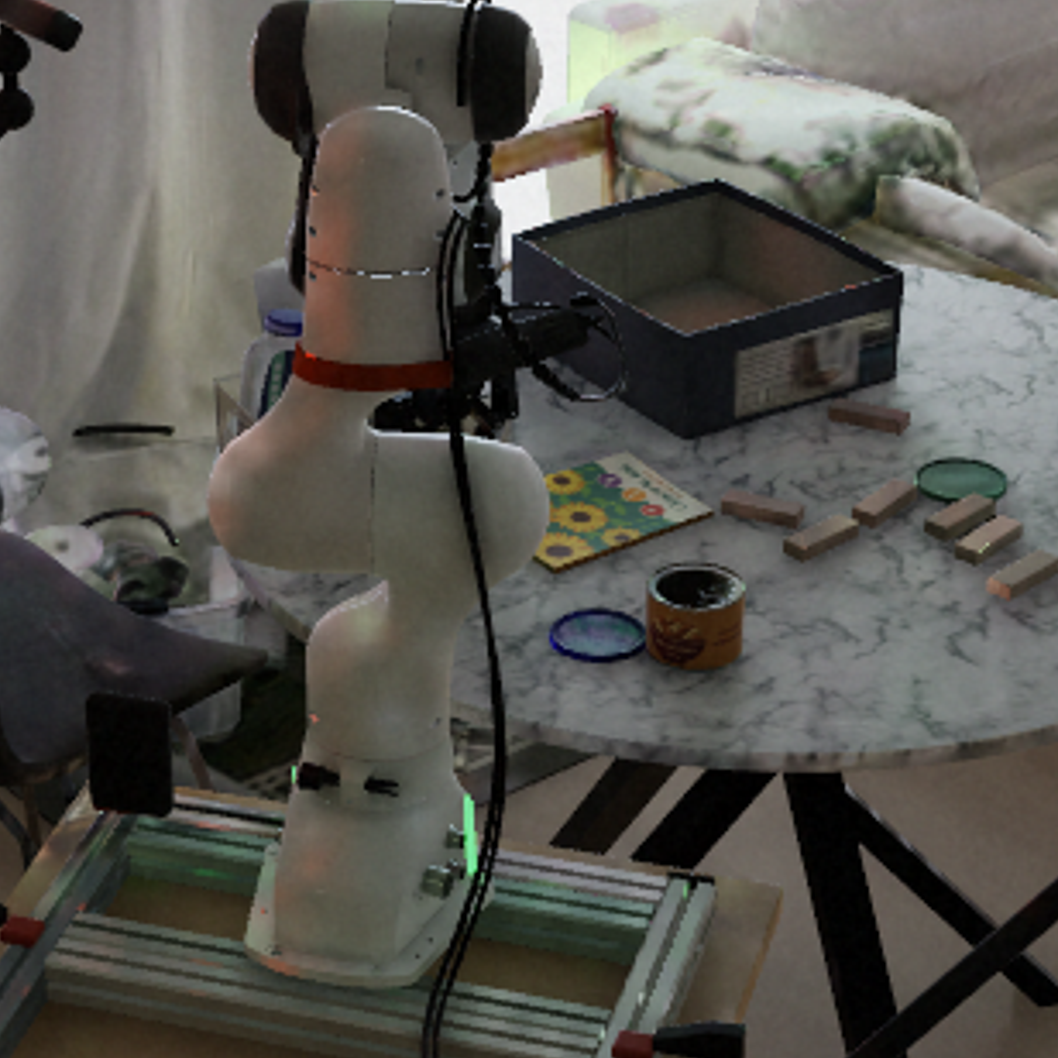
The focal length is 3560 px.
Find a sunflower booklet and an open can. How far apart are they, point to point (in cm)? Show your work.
Sunflower booklet: at (637, 503), depth ≈ 339.1 cm
Open can: at (695, 633), depth ≈ 310.9 cm
Difference in the image plane ≈ 10.7 cm
Depth difference = 339.1 - 310.9 = 28.2 cm
Straight-line distance = √(difference in the image plane² + depth difference²) = √(10.7² + 28.2²) = 30.2 cm
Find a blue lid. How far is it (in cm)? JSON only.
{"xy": [571, 637], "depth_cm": 318.6}
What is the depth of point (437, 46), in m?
2.623
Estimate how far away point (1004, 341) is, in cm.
367.5
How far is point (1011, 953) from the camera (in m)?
2.376
